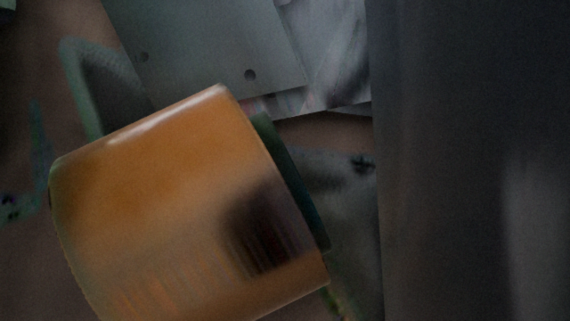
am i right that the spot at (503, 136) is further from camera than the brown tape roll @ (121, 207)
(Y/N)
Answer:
N
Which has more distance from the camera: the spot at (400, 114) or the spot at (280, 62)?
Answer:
the spot at (280, 62)
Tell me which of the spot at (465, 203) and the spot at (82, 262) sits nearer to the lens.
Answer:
the spot at (465, 203)
